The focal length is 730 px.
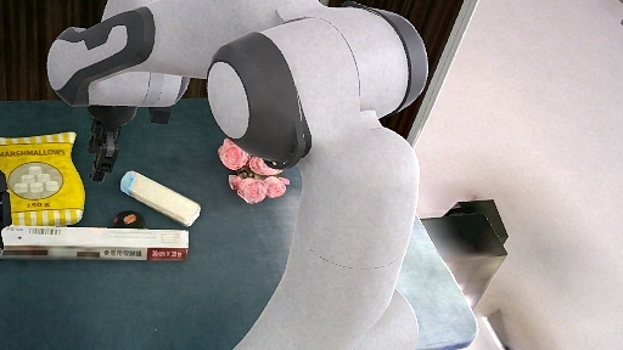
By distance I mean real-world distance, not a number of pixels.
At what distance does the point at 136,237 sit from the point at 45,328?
0.707 ft

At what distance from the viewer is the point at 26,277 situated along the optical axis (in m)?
1.21

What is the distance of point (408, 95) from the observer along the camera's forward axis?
683 millimetres

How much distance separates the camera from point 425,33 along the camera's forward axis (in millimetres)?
1574

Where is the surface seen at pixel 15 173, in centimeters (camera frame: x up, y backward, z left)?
(0.3, -132.2, 53.8)

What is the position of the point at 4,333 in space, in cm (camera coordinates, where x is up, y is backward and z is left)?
(-24.7, -113.2, 47.7)

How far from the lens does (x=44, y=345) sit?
113.2 centimetres

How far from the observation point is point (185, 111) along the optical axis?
5.296ft

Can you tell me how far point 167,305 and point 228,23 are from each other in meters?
0.68

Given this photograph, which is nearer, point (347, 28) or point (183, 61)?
point (347, 28)

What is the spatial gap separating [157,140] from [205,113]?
0.14 m

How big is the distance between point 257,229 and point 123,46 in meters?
0.67

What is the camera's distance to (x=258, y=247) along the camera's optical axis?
137.4cm

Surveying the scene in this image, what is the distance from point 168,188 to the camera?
140.1 cm

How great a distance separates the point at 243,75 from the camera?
591mm

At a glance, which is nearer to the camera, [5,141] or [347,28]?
[347,28]
